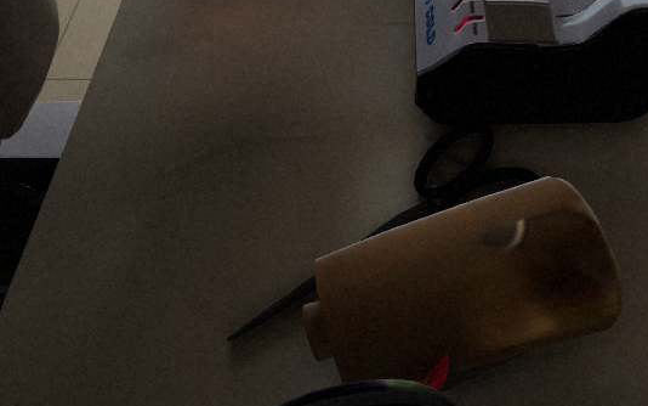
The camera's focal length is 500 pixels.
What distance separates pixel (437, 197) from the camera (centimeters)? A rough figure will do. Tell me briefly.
I'd estimate 26 centimetres.
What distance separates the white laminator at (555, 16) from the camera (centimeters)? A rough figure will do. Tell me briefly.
I'd estimate 23 centimetres.
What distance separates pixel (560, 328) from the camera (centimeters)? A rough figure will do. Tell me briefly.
I'd estimate 18 centimetres.
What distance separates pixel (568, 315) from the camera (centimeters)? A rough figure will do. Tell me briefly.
I'd estimate 18 centimetres.
